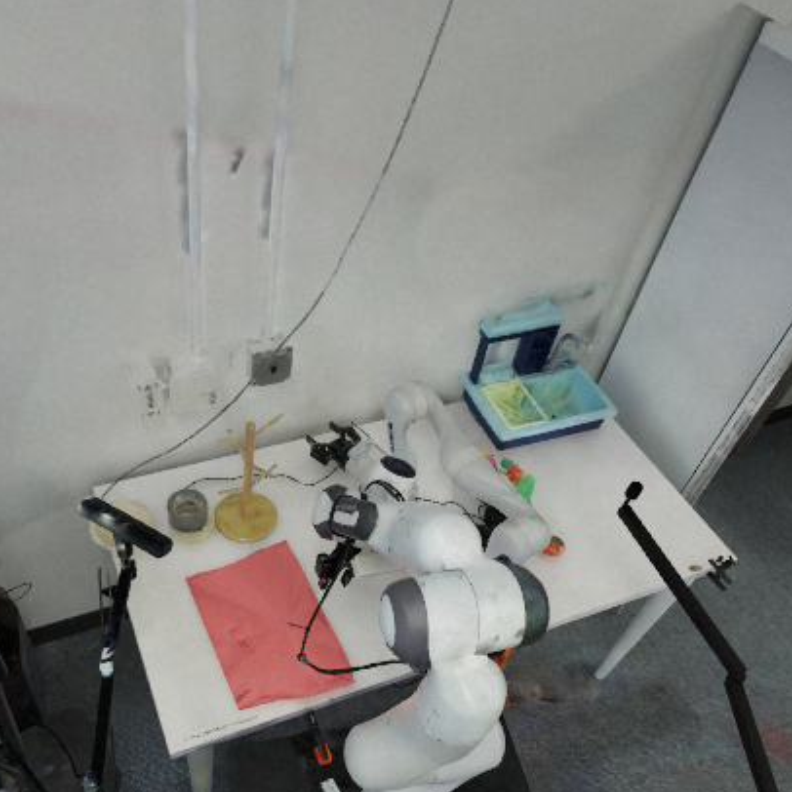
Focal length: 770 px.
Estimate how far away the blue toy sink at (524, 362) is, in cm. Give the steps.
True size ≈ 42.6 cm
Endpoints: (502, 304), (553, 438)
Apparent size = √((553 − 502)² + (438 − 304)²) = 143 px
Depth = focal length × true size ÷ apparent size = 770 × 42.6 ÷ 143 = 229.4 cm
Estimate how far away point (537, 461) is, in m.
2.233
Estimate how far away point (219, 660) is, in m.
1.743
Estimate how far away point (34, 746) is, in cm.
192.4
